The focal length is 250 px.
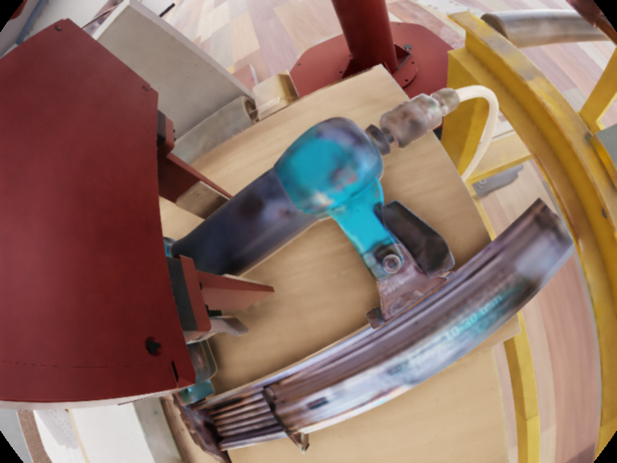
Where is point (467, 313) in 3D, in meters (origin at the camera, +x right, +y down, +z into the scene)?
(0.068, 0.035, 0.089)

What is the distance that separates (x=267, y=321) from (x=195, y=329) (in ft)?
0.301

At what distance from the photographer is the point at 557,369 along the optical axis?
16.49 inches

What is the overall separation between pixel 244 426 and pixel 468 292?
0.495 feet

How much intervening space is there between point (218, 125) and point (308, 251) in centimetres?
19.8

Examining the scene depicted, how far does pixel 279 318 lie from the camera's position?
5.76 inches

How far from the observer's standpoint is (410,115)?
0.111 m

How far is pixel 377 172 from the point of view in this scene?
0.383 ft

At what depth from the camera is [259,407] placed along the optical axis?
0.412ft

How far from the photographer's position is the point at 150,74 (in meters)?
0.167

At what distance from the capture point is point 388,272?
104 millimetres

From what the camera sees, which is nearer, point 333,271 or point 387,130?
point 387,130

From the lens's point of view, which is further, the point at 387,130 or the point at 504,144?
the point at 504,144

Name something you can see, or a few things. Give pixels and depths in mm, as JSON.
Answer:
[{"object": "cream air hose", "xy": [493, 112], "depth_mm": 146}, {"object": "teal pneumatic nail gun", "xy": [292, 196], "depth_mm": 116}]

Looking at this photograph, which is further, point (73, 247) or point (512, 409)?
point (512, 409)

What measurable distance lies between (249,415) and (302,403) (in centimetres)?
5.2

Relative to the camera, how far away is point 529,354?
357 mm

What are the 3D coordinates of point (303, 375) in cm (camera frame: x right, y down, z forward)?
(-0.3, 7.0, 10.9)
